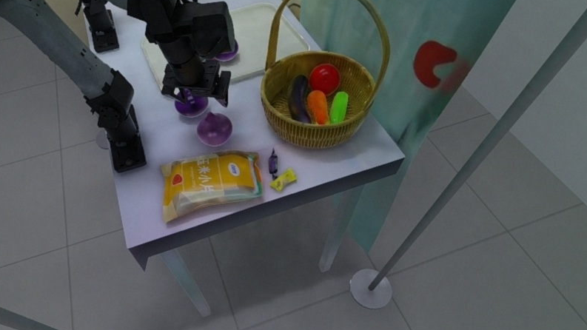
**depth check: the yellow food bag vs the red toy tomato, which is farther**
The red toy tomato

